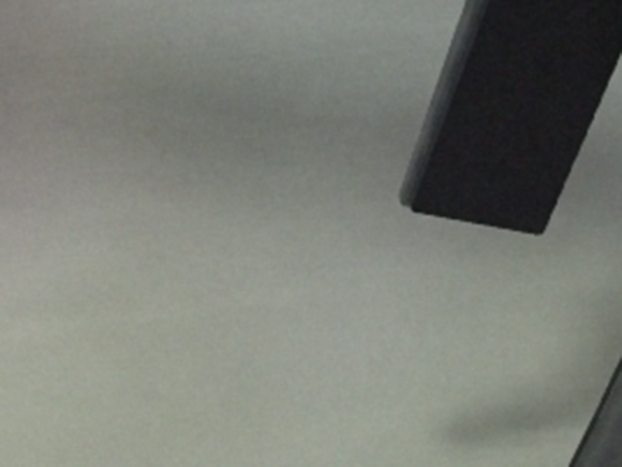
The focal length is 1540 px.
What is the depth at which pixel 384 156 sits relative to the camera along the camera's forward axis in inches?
17.44

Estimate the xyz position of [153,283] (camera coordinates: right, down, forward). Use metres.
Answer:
(-0.041, 0.013, 0.400)

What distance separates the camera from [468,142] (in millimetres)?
289

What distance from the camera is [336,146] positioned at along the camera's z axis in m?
0.45

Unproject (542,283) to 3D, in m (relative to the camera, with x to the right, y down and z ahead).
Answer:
(0.057, 0.012, 0.382)

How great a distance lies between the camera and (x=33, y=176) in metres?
0.45

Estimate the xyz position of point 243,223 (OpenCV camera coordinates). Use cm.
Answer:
(-1.8, -0.3, 42.0)

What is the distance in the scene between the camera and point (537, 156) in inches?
11.55

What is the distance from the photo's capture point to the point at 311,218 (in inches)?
16.48

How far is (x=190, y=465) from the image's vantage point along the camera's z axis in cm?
33.7

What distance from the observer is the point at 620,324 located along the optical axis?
364 millimetres

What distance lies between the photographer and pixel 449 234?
1.328 feet
